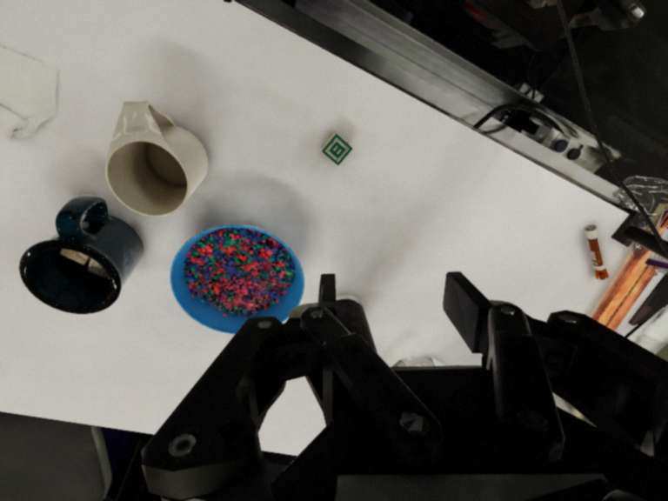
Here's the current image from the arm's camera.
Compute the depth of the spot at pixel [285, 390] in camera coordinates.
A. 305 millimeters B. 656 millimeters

B

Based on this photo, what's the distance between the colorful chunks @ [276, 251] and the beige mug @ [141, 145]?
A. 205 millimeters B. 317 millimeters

A

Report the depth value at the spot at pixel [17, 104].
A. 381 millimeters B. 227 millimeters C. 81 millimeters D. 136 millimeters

A

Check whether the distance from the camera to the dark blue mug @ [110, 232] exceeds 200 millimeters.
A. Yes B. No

A

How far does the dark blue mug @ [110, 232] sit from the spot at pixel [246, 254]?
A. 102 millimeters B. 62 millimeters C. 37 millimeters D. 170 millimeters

D

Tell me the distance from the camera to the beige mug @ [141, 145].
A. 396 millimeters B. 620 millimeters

A

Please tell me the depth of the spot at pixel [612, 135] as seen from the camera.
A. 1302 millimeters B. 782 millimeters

A

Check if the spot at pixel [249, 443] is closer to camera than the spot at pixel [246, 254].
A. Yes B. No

A

